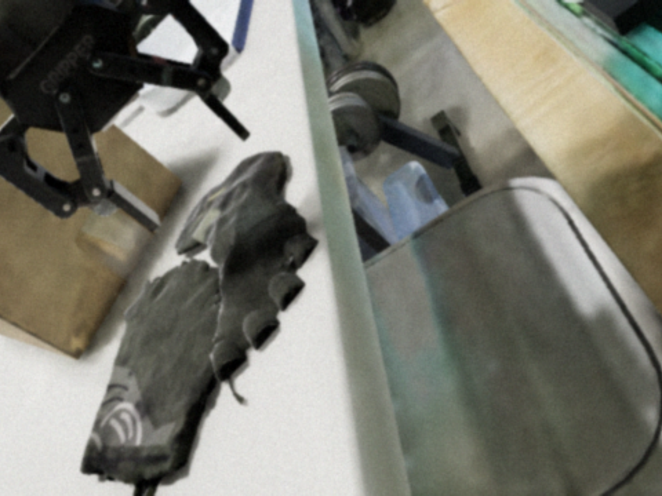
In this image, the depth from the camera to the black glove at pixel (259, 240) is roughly 38.1cm.
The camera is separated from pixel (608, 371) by 46.8cm.
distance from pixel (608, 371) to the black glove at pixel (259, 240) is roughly 28.9cm
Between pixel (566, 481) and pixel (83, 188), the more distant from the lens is pixel (566, 481).
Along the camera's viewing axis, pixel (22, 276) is 46.5cm out.
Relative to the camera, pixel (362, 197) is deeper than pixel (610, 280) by 85.0cm.
